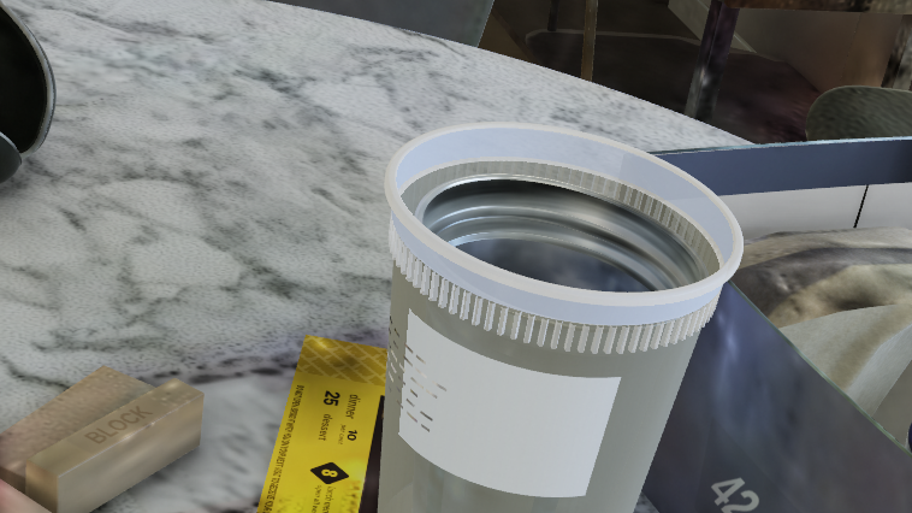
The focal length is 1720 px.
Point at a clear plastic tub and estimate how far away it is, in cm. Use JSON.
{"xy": [523, 432], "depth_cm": 53.9}
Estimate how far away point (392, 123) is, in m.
0.925
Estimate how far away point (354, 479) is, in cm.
65.9
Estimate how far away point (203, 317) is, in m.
0.729
